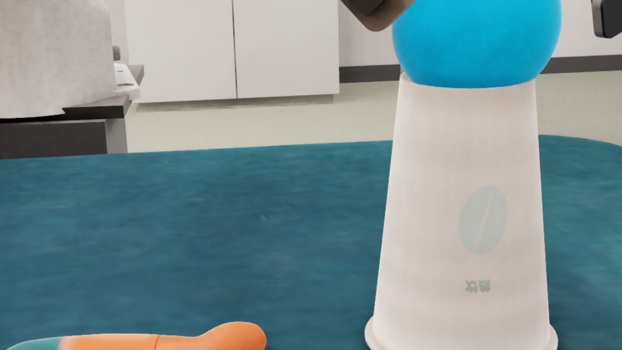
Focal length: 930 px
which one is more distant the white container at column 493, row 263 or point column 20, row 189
Point column 20, row 189
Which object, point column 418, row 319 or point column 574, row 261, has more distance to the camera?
Point column 574, row 261
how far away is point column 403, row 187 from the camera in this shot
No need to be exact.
35 cm
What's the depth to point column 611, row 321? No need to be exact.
39 cm
